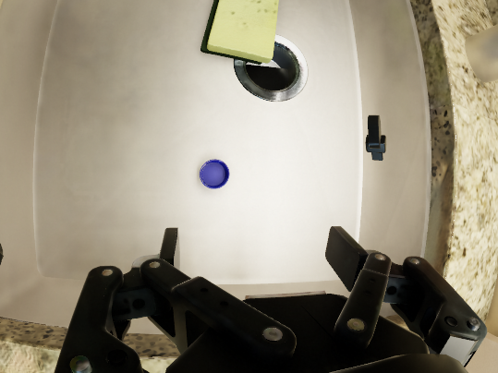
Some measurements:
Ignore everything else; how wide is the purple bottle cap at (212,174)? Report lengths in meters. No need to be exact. 0.03 m
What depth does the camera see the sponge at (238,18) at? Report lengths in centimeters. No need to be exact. 26 cm
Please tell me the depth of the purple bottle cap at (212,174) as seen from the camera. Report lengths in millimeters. 295 mm
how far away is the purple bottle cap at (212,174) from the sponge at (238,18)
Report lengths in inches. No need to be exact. 7 in
